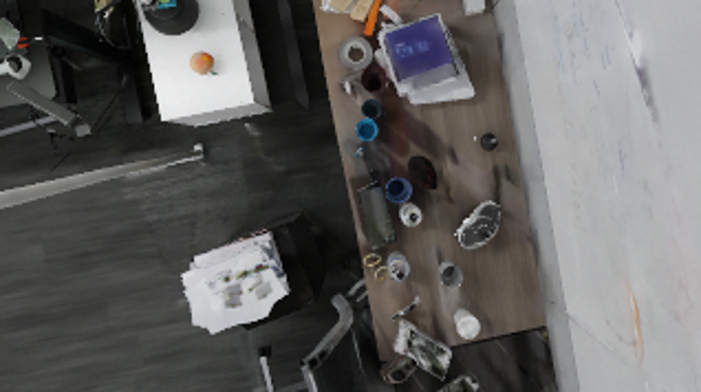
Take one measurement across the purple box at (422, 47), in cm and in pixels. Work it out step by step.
Physical span ≈ 18.0 cm
Opposite edges: (390, 60), (444, 40)
Span in the image = √((444 − 390)² + (60 − 40)²) = 58 px
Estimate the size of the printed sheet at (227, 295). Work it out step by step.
Physical span ≈ 31.6 cm
Opposite edges: (191, 314), (274, 273)
Span in the image = √((274 − 191)² + (314 − 273)²) = 93 px
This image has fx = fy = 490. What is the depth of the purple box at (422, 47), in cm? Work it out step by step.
Distance = focal length × physical span / span in the image = 490 × 18.0 / 58 = 152.1 cm
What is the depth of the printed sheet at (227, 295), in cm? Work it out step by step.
Distance = focal length × physical span / span in the image = 490 × 31.6 / 93 = 166.5 cm
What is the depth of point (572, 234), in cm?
147.1
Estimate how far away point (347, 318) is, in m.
1.70
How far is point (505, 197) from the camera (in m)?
1.81
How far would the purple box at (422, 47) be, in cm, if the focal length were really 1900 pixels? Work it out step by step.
Distance = focal length × physical span / span in the image = 1900 × 18.0 / 58 = 589.7 cm
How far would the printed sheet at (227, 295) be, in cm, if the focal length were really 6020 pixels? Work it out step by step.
Distance = focal length × physical span / span in the image = 6020 × 31.6 / 93 = 2045.5 cm
